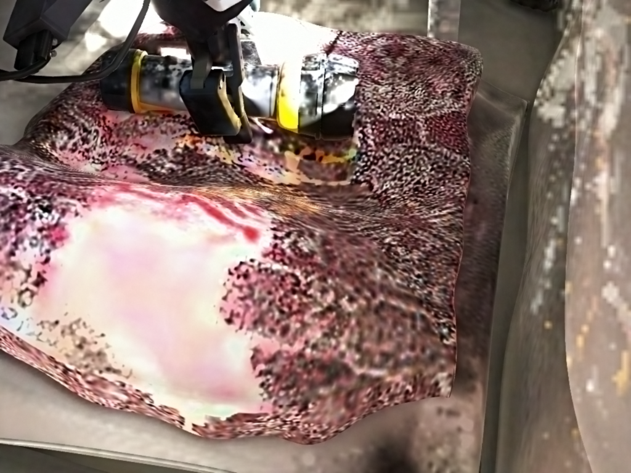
What's the camera depth reading for the surface at (x=416, y=308)? 48.7 cm
What distance separates the surface at (x=472, y=26) from the surface at (x=444, y=239)? 44.2 cm
distance camera the surface at (x=472, y=26) 90.9 cm
Say which is nearer to the lens: the surface at (x=60, y=448) or the surface at (x=367, y=0). The surface at (x=60, y=448)
How far from the camera would you say the surface at (x=111, y=396) is? 45.9 cm
